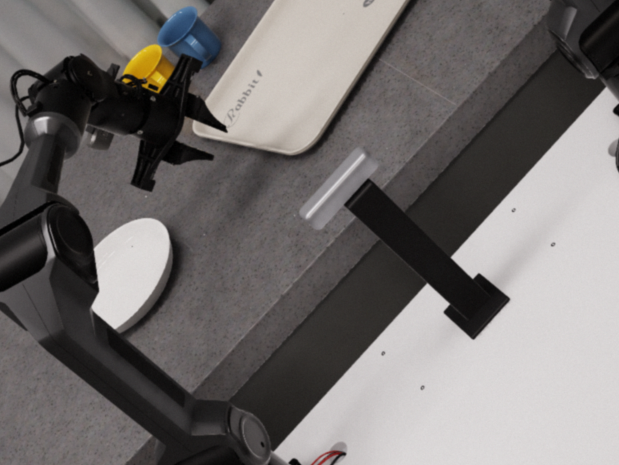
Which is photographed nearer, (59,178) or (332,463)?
(59,178)

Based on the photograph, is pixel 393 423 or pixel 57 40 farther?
pixel 57 40

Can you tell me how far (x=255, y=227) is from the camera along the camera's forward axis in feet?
4.88

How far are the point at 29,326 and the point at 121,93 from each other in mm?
338

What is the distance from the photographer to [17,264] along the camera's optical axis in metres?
1.09

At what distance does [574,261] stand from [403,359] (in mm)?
221

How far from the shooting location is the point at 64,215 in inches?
43.32

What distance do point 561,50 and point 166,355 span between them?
58.5cm

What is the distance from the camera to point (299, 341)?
4.770ft

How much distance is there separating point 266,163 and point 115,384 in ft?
1.64

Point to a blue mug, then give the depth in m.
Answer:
(183,25), 1.809 m

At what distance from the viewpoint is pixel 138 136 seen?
1375mm

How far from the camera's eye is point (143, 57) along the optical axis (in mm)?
1800

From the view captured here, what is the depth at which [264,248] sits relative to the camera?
144.9 centimetres

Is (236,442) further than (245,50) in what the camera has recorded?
No

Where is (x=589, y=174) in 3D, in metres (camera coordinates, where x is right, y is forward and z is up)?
(0.309, 1.318, 0.064)

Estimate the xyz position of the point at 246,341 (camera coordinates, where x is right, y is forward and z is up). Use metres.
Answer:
(-0.072, 1.386, -0.125)

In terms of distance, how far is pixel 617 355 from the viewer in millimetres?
1171
